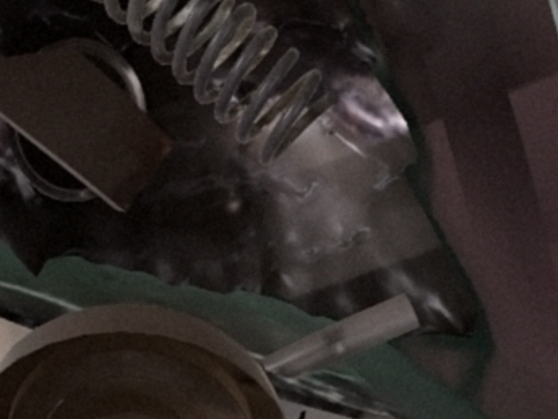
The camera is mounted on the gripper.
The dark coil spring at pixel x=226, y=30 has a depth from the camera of 10.7 inches.
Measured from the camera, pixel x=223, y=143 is 13.8 inches away.
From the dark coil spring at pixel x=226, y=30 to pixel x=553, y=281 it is 7.2 inches.
